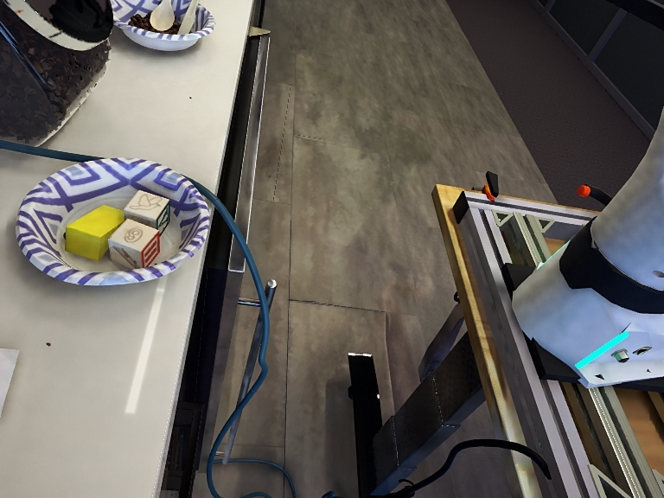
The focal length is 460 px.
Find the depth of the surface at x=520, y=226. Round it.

29 inches

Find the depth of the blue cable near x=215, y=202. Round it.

19 inches

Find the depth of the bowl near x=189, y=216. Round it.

17 inches

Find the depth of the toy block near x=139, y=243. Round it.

15 inches

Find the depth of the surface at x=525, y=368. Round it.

22 inches

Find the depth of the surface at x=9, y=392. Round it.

13 inches

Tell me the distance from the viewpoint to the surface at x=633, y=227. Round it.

18 inches

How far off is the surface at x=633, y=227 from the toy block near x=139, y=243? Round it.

18 inches

